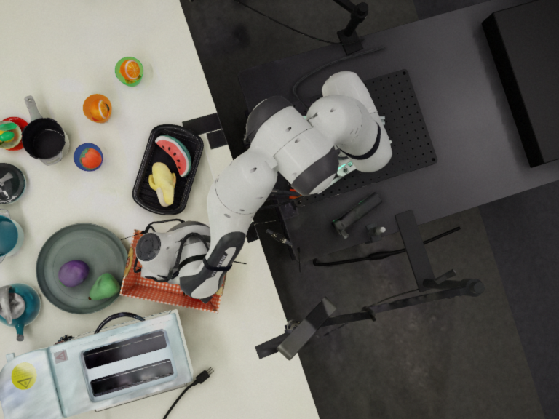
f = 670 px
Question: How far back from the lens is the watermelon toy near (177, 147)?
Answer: 6.2 feet.

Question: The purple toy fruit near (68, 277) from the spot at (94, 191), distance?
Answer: 0.8 feet.

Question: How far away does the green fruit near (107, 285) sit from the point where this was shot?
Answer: 6.0 feet.

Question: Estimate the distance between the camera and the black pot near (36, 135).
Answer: 6.2 feet.

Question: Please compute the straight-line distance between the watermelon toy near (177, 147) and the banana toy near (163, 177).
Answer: 0.3 feet.

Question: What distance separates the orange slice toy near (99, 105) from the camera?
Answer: 6.0 feet.

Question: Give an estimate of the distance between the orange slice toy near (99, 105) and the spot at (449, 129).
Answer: 3.4 feet.

